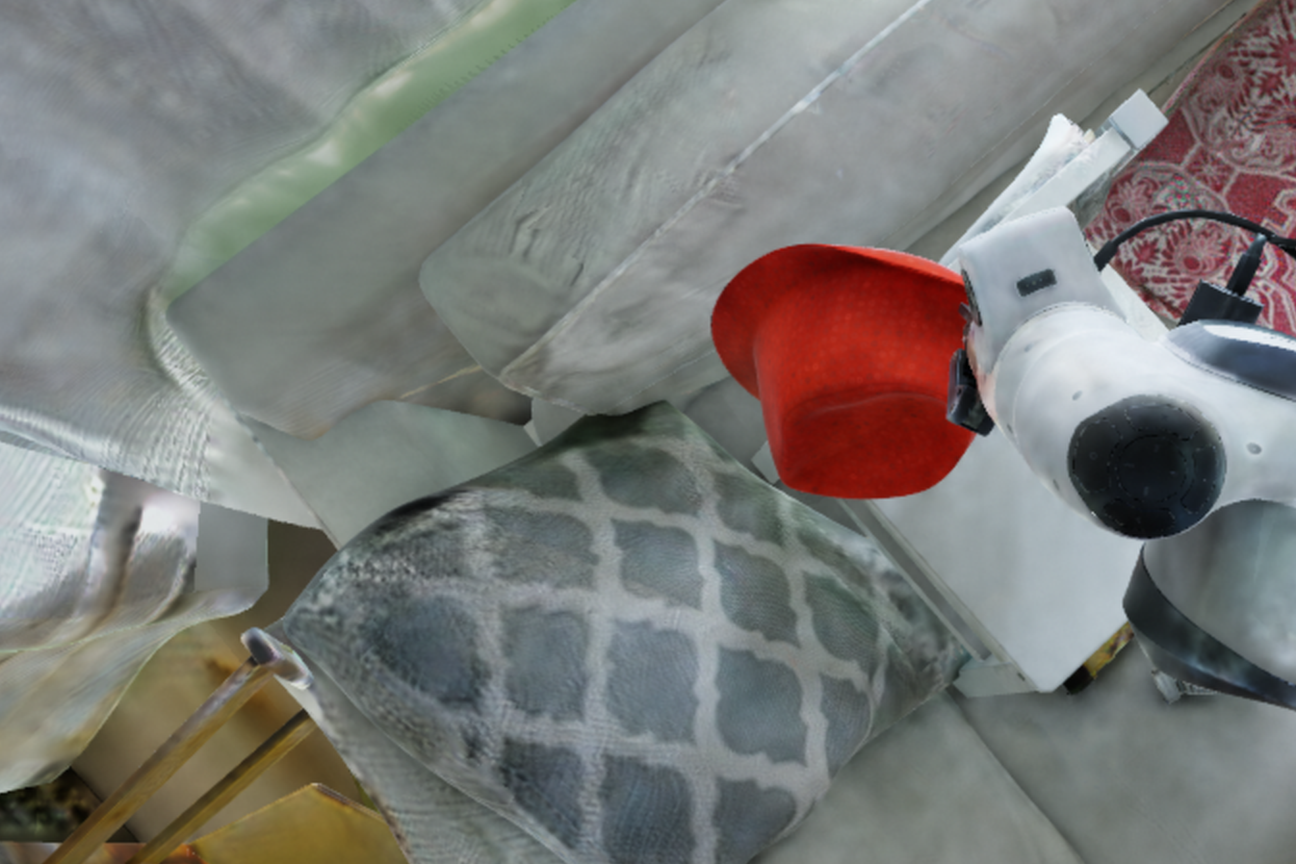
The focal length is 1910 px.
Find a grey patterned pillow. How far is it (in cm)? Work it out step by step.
Pixel: (703, 622)
Opposite edges: (404, 855), (805, 506)
Size in the image = sqrt((805 - 404)^2 + (855 - 506)^2) = 532 px
True size: about 43.3 cm
Distance from the camera = focal length * true size / size in the image = 1910 * 43.3 / 532 = 155.5 cm
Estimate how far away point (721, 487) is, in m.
1.63
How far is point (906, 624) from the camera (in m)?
1.63
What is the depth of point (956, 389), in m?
1.13
